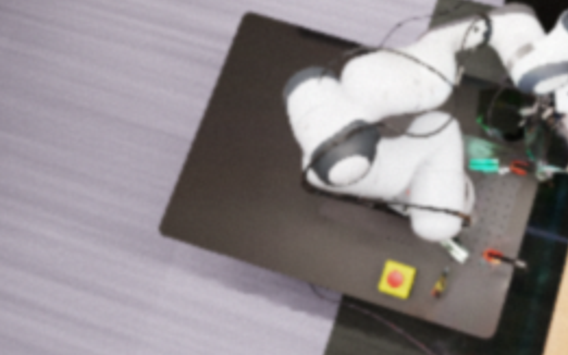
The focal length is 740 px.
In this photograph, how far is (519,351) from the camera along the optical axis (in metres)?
2.509

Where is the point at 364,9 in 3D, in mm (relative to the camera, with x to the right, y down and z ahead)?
(312, -659, 2860)

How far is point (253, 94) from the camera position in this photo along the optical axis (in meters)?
2.015

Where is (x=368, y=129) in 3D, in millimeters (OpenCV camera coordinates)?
(133, -75, 1160)

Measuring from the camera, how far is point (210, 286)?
285.8cm

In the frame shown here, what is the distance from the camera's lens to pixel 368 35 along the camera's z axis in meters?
2.838

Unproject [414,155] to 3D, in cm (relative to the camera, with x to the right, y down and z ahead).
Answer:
(24.1, -3.9, 135.6)

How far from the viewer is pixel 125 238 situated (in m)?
2.981

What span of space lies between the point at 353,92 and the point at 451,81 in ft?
0.550

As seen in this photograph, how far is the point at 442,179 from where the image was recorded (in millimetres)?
1398

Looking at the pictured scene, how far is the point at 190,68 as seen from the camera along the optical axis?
9.920 ft

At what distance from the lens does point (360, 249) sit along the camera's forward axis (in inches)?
73.63

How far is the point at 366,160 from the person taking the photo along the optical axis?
45.97 inches
